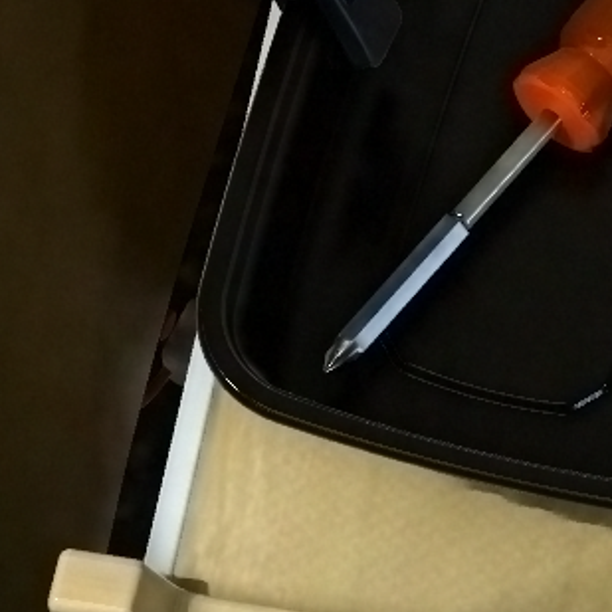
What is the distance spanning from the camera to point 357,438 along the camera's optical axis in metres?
1.127

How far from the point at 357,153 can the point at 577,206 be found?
0.062 meters

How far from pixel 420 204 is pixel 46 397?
457 mm

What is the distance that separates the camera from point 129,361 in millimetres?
1782

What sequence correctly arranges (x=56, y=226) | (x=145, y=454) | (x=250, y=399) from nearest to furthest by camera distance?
(x=250, y=399) < (x=56, y=226) < (x=145, y=454)

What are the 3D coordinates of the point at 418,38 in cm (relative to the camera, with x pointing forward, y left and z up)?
(122.5, -3.1, 7.4)

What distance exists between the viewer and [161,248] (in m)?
1.807

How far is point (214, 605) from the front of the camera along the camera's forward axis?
3.852 feet

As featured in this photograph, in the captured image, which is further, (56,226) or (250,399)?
(56,226)

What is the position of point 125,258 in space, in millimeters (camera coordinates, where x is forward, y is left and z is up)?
(1733, 71, 19)

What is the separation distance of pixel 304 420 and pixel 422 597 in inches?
2.94

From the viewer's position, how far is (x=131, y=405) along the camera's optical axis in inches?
71.04

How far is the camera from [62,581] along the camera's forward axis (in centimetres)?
116.0

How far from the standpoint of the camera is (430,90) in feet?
3.997

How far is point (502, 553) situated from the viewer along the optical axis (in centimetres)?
118.0

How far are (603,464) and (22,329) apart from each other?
0.455 meters

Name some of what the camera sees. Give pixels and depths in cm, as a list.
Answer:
- orange screwdriver (601,48): 119.1 cm

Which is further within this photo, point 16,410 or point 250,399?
point 16,410
